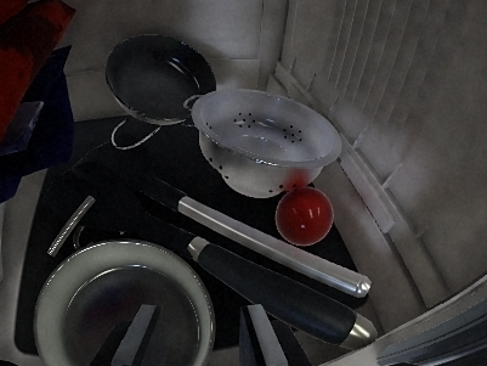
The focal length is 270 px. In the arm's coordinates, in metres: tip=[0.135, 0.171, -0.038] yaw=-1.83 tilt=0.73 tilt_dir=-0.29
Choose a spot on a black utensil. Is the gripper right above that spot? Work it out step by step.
Black utensil: at (237, 270)
Where the gripper would land: (203, 346)
Offset right in the picture ~ 0.016 m
Offset up in the picture ~ 0.035 m
Picture right, in the arm's axes = (cos(yaw), sin(yaw)) = (cos(-1.83), sin(-1.83)) = (-0.256, -0.967)
Picture up, in the arm's axes = (-sin(yaw), cos(yaw)) = (0.967, -0.256)
Move = offset right * picture right + offset up * picture up = 0.016 * (-0.256, -0.967) + 0.035 * (0.967, -0.256) = (0.030, -0.024) m
Goal = tip + move = (0.135, 0.171) + (0.030, -0.024) = (0.165, 0.147) m
Distance to move = sqrt(0.030**2 + (-0.024)**2) = 0.038 m
Lined up (within 0.02 m)? 0.038 >= 0.02, so no
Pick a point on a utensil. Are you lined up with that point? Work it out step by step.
Utensil: at (324, 271)
Where the gripper would land: (203, 346)
Offset right in the picture ~ 0.056 m
Offset up in the picture ~ 0.026 m
Picture right, in the arm's axes = (cos(yaw), sin(yaw)) = (cos(-1.83), sin(-1.83)) = (-0.256, -0.967)
Picture up, in the arm's axes = (-sin(yaw), cos(yaw)) = (0.967, -0.256)
Move = offset right * picture right + offset up * picture up = 0.056 * (-0.256, -0.967) + 0.026 * (0.967, -0.256) = (0.011, -0.061) m
Goal = tip + move = (0.135, 0.171) + (0.011, -0.061) = (0.146, 0.110) m
Distance to move = sqrt(0.011**2 + (-0.061)**2) = 0.062 m
Lined up (within 0.02 m)? 0.062 >= 0.02, so no
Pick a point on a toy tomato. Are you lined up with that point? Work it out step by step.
Toy tomato: at (306, 214)
Where the gripper would land: (203, 346)
Offset right in the picture ~ 0.059 m
Offset up in the picture ~ 0.066 m
Picture right, in the arm's axes = (cos(yaw), sin(yaw)) = (cos(-1.83), sin(-1.83)) = (-0.256, -0.967)
Picture up, in the arm's axes = (-sin(yaw), cos(yaw)) = (0.967, -0.256)
Move = offset right * picture right + offset up * picture up = 0.059 * (-0.256, -0.967) + 0.066 * (0.967, -0.256) = (0.049, -0.074) m
Goal = tip + move = (0.135, 0.171) + (0.049, -0.074) = (0.184, 0.097) m
Distance to move = sqrt(0.049**2 + (-0.074)**2) = 0.089 m
Lined up (within 0.02 m)? 0.089 >= 0.02, so no
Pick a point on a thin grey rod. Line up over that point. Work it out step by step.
Thin grey rod: at (88, 203)
Where the gripper would land: (203, 346)
Offset right in the picture ~ -0.074 m
Offset up in the picture ~ 0.078 m
Picture right, in the arm's axes = (cos(yaw), sin(yaw)) = (cos(-1.83), sin(-1.83)) = (-0.256, -0.967)
Picture up, in the arm's axes = (-sin(yaw), cos(yaw)) = (0.967, -0.256)
Move = offset right * picture right + offset up * picture up = -0.074 * (-0.256, -0.967) + 0.078 * (0.967, -0.256) = (0.094, 0.052) m
Goal = tip + move = (0.135, 0.171) + (0.094, 0.052) = (0.229, 0.223) m
Distance to move = sqrt(0.094**2 + 0.052**2) = 0.107 m
Lined up before moving (within 0.02 m)? 0.107 >= 0.02, so no
